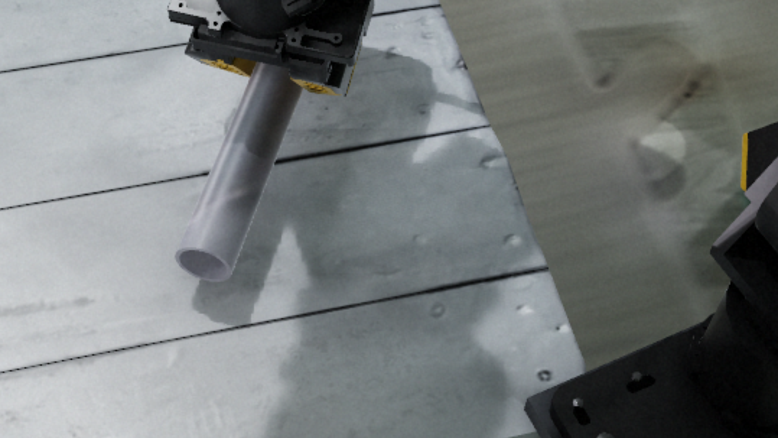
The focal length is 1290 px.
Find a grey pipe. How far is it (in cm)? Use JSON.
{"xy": [248, 148], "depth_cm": 66.7}
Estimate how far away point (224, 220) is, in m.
0.639
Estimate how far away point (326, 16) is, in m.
0.640
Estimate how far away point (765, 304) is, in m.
0.563
